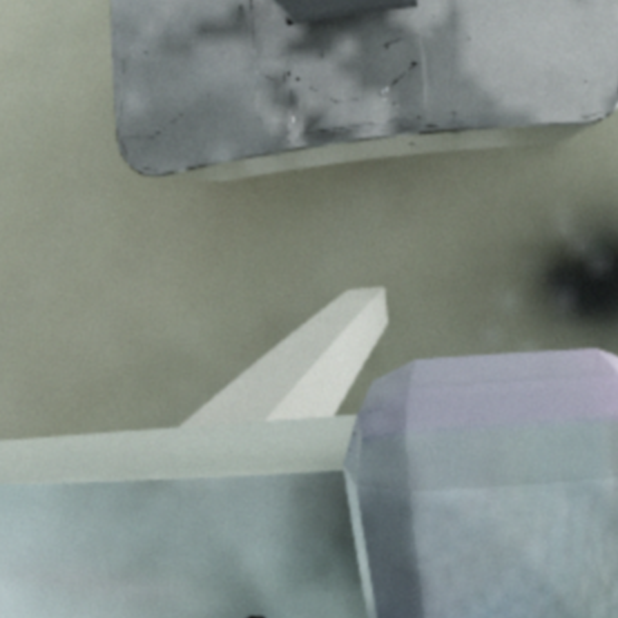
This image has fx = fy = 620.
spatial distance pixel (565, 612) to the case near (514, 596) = 0.007 meters.
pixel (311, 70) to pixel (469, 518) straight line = 0.554 meters.
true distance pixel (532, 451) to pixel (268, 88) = 0.561 meters.
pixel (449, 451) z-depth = 0.064 meters.
